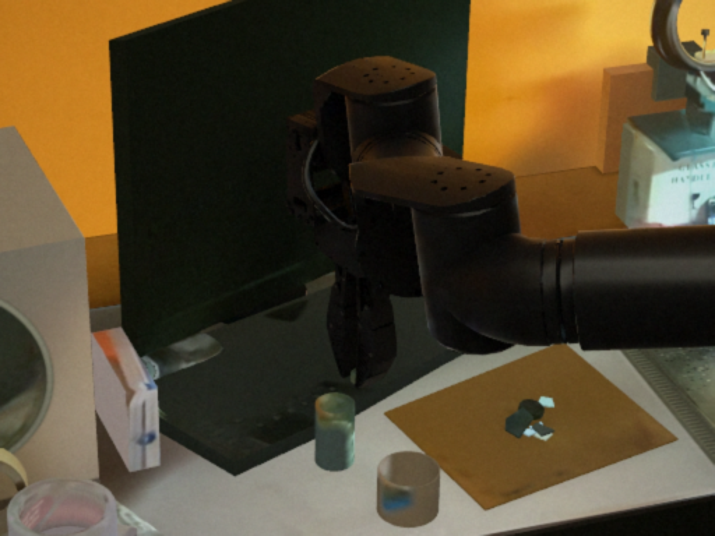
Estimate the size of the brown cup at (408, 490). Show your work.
Real span ≈ 7.3 cm
Endpoints: (408, 451), (408, 527)
Span in the image = 527 − 451 = 76 px
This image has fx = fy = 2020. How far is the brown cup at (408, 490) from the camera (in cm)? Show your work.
Depth = focal length × real span / span in the image = 2020 × 7.3 / 76 = 194.0 cm
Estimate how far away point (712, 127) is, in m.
2.278
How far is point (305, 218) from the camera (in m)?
1.789
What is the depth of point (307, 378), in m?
2.040
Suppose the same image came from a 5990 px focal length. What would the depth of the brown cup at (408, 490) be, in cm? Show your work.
Depth = focal length × real span / span in the image = 5990 × 7.3 / 76 = 575.4 cm
